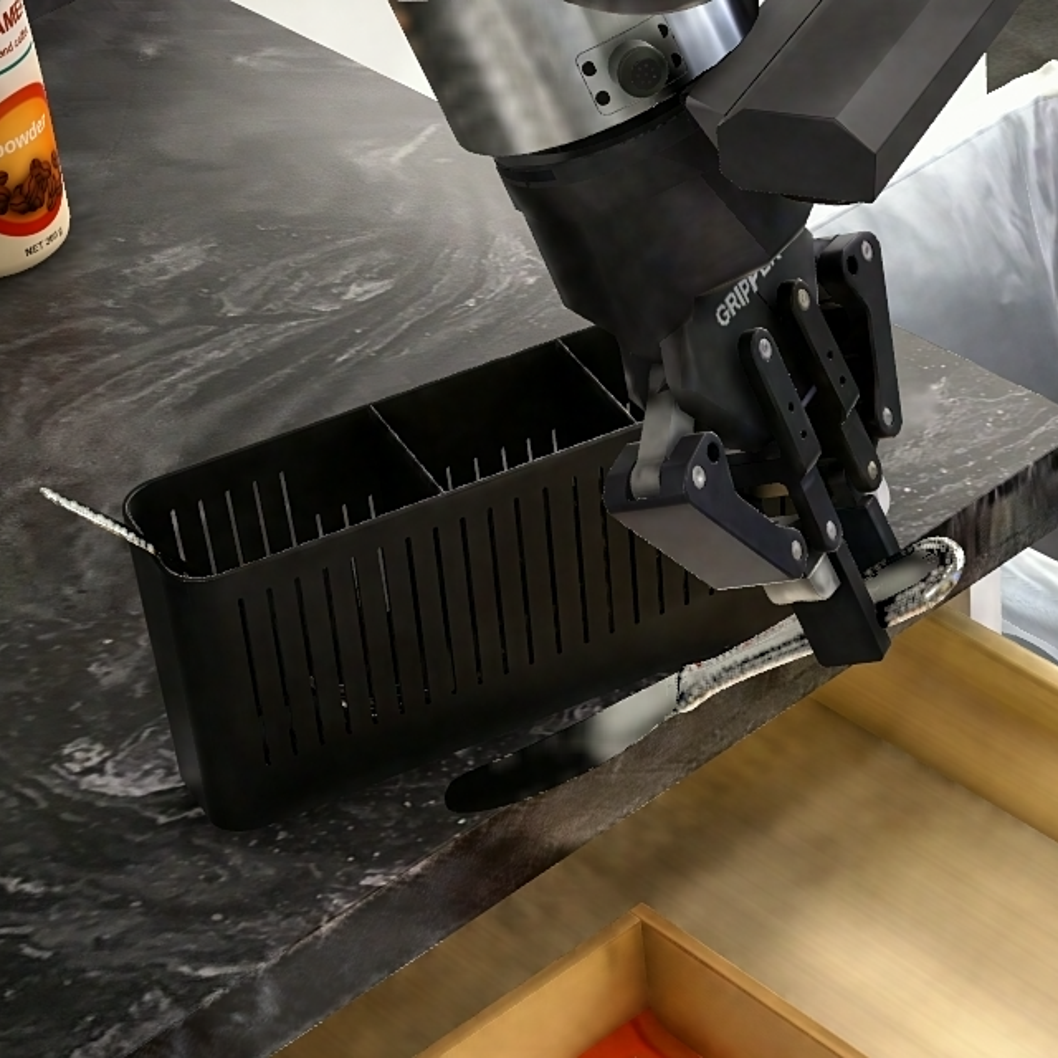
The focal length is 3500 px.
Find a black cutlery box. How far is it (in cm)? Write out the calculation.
Location: (488, 544)
Edges: (373, 401), (502, 733)
Size in the image = sqrt((502 - 373)**2 + (733 - 401)**2) = 356 px
Actual size ~ 12.4 cm
Depth = focal length * actual size / size in the image = 3500 * 12.4 / 356 = 121.9 cm
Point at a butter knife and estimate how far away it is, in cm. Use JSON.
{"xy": [625, 718], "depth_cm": 105.5}
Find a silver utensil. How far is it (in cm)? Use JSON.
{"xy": [119, 529], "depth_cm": 110.3}
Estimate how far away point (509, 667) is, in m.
1.199
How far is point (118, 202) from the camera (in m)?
1.530
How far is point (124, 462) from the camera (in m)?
1.368
